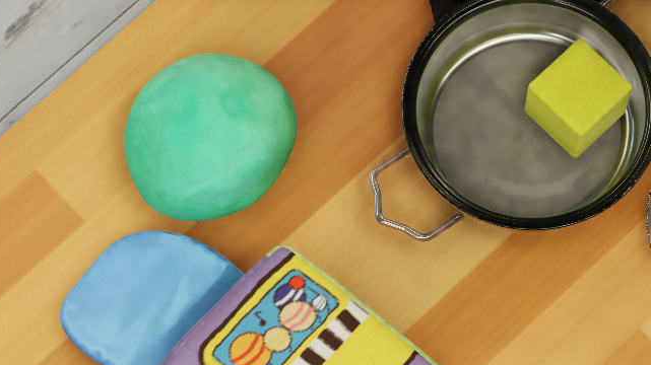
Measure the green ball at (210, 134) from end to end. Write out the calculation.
Actual span ~ 6.8 cm
Opposite edges: (131, 174), (289, 95)
Apparent span = sqrt((289 - 131)**2 + (174 - 95)**2) = 177 px
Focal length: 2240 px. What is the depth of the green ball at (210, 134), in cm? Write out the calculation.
Depth = focal length * actual span / apparent span = 2240 * 6.8 / 177 = 86.1 cm
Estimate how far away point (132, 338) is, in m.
0.870
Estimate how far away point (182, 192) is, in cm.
84.7
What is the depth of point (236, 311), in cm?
79.7
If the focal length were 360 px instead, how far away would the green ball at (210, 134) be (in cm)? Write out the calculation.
Depth = focal length * actual span / apparent span = 360 * 6.8 / 177 = 13.8 cm
